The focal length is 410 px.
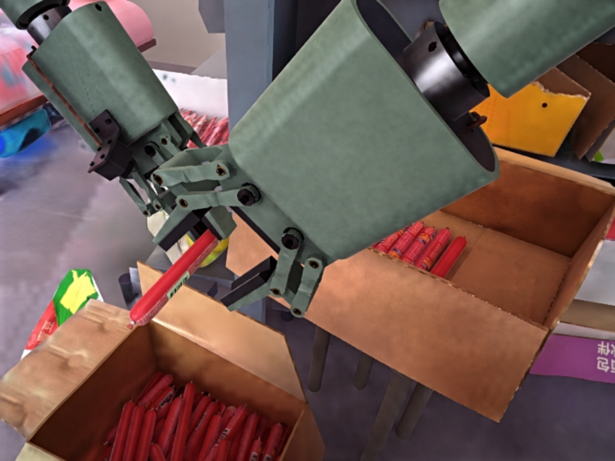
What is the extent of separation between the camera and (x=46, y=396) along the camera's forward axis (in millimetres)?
539

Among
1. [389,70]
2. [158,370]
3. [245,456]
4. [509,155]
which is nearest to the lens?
[389,70]

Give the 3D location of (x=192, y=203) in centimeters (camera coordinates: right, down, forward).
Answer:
(-6.8, -1.6, 24.3)

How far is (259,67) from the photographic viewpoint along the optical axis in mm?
571

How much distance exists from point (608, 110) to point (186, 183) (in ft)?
2.010

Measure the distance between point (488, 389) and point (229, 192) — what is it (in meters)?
0.282

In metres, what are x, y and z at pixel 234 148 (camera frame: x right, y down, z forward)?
(-0.037, -0.041, 0.208)

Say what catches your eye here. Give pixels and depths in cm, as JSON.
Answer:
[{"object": "red sausage", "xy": [183, 264], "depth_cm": 35.4}]

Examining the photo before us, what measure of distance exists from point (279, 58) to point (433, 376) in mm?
594

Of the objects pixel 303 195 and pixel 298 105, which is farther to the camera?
pixel 303 195

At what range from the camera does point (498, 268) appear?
487 millimetres

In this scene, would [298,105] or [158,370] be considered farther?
[158,370]

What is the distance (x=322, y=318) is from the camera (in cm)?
43.8

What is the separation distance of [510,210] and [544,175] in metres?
0.064

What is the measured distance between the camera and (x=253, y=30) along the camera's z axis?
54.3cm

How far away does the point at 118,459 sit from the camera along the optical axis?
1.941 ft

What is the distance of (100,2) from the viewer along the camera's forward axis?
307 mm

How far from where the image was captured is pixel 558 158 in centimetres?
61.7
